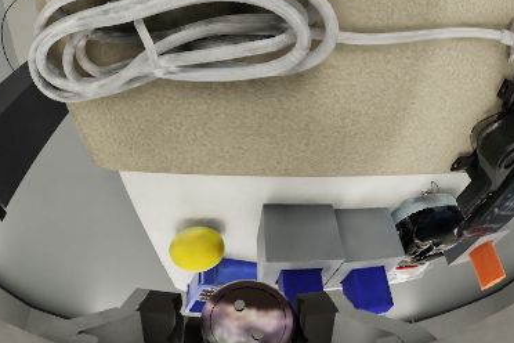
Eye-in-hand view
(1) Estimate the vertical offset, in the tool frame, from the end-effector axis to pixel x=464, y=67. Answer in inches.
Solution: up 4.8
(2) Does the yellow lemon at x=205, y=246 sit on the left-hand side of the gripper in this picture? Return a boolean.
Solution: True
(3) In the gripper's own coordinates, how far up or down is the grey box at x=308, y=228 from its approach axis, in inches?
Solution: down 1.1
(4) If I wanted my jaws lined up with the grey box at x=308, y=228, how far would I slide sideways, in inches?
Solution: right 3.2
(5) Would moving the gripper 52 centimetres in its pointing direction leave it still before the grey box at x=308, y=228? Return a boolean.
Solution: False
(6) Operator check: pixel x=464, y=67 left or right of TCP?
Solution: right
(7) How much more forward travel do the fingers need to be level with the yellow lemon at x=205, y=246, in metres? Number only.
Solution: 0.249
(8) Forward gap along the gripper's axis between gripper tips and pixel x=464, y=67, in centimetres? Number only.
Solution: 7.3
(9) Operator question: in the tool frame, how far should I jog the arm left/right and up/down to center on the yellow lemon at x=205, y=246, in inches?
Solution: left 1.7; down 2.2
